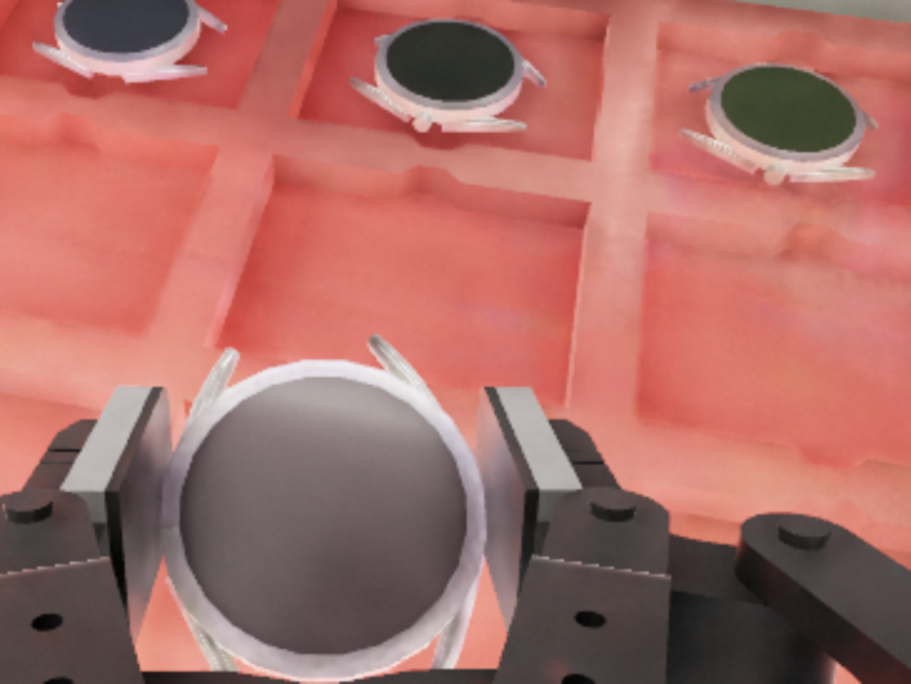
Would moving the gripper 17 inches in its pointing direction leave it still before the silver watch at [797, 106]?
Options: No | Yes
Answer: No
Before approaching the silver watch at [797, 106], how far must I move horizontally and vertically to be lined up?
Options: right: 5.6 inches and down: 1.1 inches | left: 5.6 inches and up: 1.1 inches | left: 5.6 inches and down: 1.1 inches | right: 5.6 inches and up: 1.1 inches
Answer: right: 5.6 inches and up: 1.1 inches
